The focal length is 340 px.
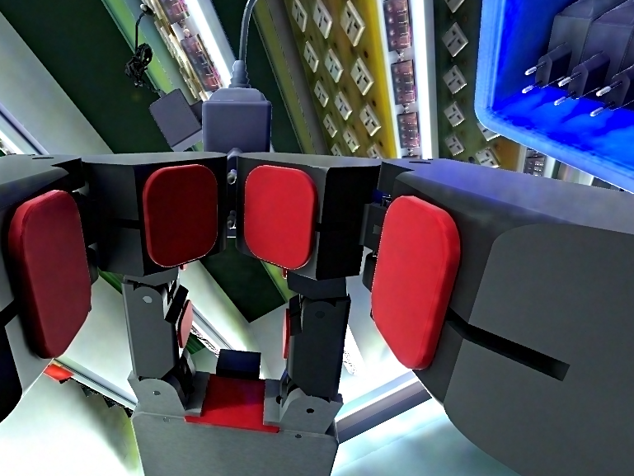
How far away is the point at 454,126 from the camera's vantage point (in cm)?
85.0

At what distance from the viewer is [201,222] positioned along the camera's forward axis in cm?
11.7

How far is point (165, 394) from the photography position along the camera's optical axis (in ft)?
0.797

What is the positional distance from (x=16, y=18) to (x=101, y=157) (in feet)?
2.080

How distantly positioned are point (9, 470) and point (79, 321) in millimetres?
845

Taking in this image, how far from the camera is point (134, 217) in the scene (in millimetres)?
97

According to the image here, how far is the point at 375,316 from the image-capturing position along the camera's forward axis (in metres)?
0.092

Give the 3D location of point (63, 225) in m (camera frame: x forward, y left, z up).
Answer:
(0.063, 0.056, 0.003)

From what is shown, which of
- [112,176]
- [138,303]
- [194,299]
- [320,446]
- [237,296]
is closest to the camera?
[112,176]

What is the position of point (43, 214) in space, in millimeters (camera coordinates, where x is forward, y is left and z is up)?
(55, 54, 5)

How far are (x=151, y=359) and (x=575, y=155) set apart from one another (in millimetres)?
400

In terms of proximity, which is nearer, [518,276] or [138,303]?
[518,276]

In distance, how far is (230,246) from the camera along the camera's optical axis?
0.930 metres

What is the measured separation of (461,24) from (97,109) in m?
0.678

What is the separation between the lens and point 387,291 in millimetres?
86

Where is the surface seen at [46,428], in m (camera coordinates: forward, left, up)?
(0.652, 0.643, -0.456)

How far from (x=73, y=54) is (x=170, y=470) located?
0.662 meters

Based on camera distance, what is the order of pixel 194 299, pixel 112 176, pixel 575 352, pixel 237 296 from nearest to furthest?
pixel 575 352
pixel 112 176
pixel 194 299
pixel 237 296

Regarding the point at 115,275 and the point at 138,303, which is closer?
the point at 138,303

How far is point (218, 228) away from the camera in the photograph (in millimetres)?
128

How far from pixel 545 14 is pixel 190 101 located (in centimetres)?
54.6

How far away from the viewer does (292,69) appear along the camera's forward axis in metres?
0.736

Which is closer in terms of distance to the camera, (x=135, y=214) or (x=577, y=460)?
(x=577, y=460)
